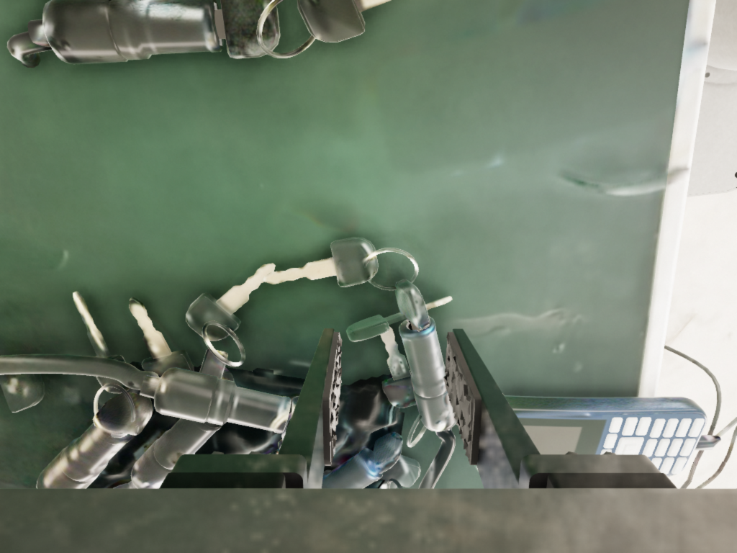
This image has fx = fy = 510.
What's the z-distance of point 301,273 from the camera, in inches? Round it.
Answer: 9
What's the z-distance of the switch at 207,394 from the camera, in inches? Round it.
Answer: 9
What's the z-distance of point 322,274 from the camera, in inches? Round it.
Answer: 9
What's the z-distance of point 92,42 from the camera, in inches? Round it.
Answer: 7
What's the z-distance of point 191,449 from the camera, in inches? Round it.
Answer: 9
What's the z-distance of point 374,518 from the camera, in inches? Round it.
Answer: 3
